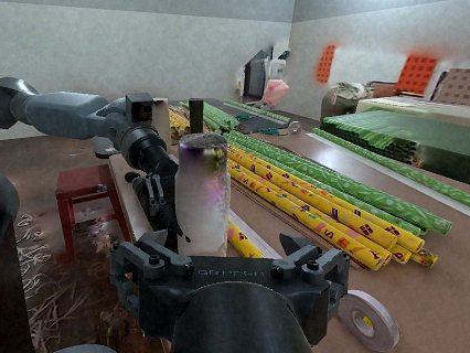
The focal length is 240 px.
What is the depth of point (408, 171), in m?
0.726
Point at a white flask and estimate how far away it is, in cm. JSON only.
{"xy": [196, 205], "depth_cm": 27.0}
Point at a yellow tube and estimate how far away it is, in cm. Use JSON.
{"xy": [340, 216], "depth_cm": 49.4}
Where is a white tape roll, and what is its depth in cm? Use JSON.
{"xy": [390, 332], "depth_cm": 27.6}
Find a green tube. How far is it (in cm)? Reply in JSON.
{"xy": [270, 115], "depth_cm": 142.1}
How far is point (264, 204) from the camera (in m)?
0.594
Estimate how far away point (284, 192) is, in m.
0.606
